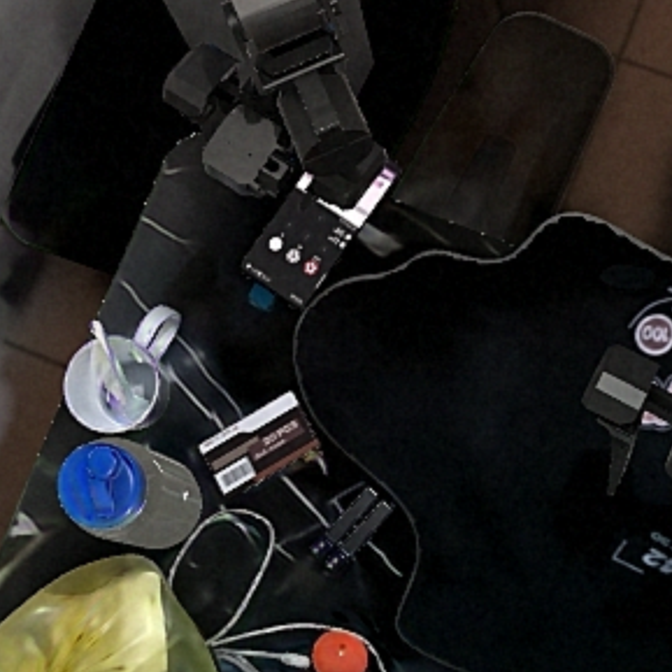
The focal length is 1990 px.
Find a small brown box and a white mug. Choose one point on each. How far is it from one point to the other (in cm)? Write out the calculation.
Small brown box: pixel (238, 461), depth ~ 173.8 cm
White mug: pixel (98, 387), depth ~ 176.4 cm
Offset across the image ~ 14.0 cm
Depth offset = 176.4 - 173.8 = 2.6 cm
Total distance = sqrt(offset across the image**2 + depth offset**2) = sqrt(14.0**2 + 2.6**2) = 14.2 cm
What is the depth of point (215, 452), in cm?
174.2
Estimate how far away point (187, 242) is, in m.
1.81
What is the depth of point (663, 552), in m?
1.63
